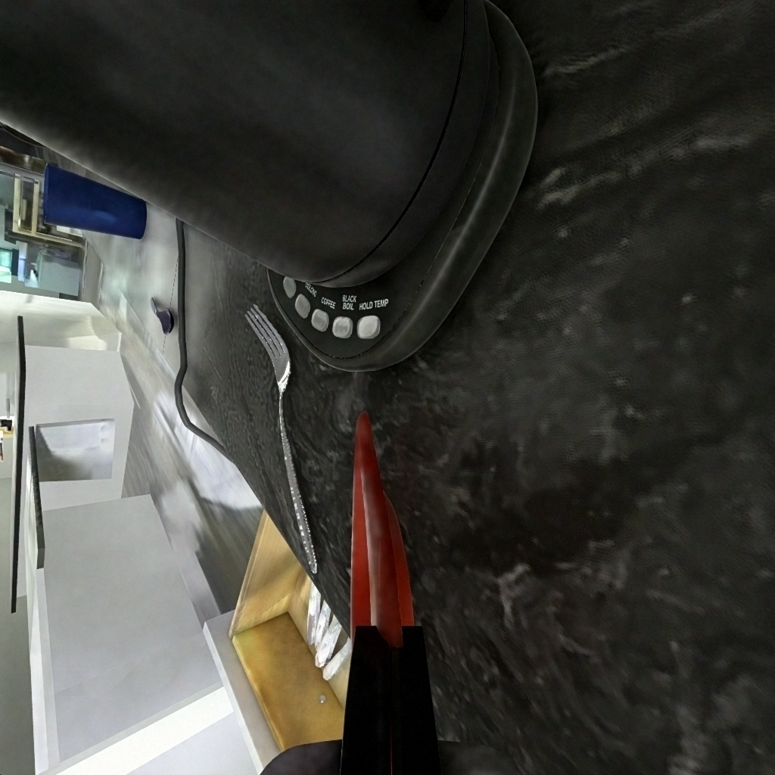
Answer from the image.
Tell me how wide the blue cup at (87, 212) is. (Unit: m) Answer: 0.069
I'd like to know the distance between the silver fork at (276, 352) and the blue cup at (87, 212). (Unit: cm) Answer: 46.6
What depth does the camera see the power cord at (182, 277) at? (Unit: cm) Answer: 46.2
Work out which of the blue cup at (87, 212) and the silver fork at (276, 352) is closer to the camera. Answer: silver fork
